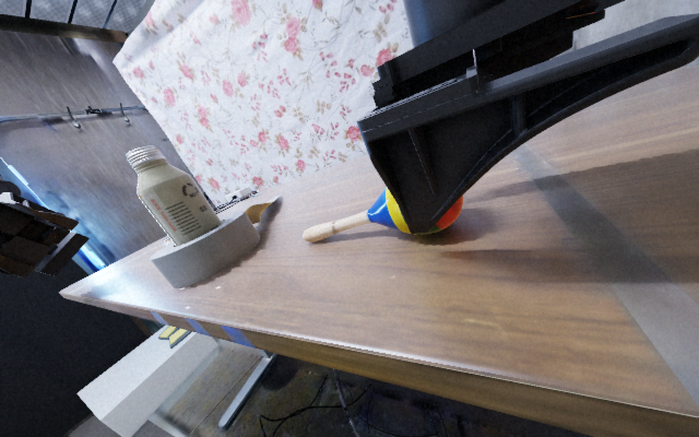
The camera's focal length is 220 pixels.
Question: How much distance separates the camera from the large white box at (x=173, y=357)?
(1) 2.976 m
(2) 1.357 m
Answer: 2

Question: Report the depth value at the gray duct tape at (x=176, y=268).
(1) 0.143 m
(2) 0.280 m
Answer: 2

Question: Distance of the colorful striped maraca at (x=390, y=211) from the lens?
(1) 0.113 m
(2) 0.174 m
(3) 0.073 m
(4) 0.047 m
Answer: 2

